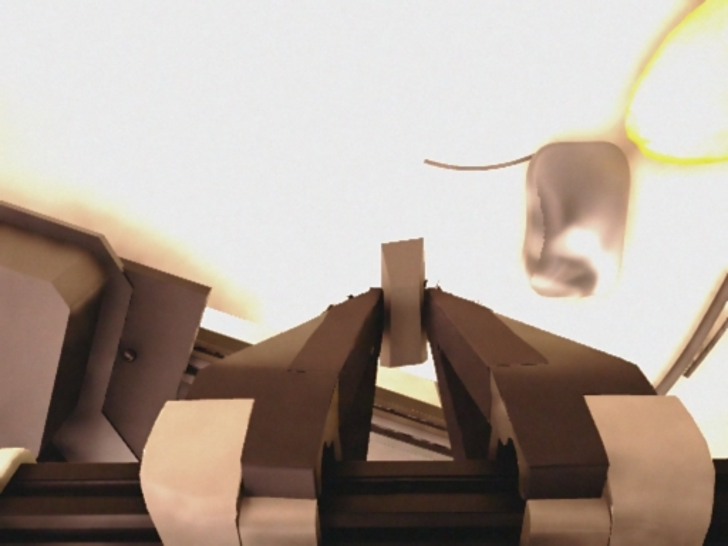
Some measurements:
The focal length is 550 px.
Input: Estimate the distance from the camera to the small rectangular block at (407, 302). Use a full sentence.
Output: The estimated depth of the small rectangular block at (407, 302) from the camera is 15.1 cm.
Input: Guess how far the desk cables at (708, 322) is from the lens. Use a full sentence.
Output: Looking through the camera, the desk cables at (708, 322) are about 36.5 cm away.
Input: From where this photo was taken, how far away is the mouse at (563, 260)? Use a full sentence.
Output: The mouse at (563, 260) lies at roughly 31.7 cm from the camera.
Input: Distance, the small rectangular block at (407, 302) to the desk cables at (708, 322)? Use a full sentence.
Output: The small rectangular block at (407, 302) and the desk cables at (708, 322) are 30.7 cm apart.
